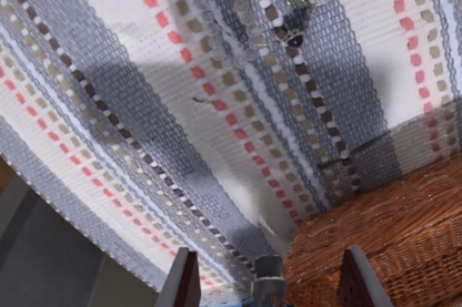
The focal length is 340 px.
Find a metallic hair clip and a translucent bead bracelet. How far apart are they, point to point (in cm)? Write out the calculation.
Metallic hair clip: pixel (265, 278), depth ≈ 11.0 cm
Translucent bead bracelet: pixel (249, 55), depth ≈ 18.7 cm
Difference across the image ≈ 9.4 cm
Depth difference = 18.7 − 11.0 = 7.7 cm
Distance = √(difference across the image² + depth difference²) = √(9.4² + 7.7²) = 12.2 cm
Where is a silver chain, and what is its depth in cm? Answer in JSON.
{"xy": [292, 36], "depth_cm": 17.2}
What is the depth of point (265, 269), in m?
0.125
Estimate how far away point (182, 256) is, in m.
0.110
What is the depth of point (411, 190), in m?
0.229
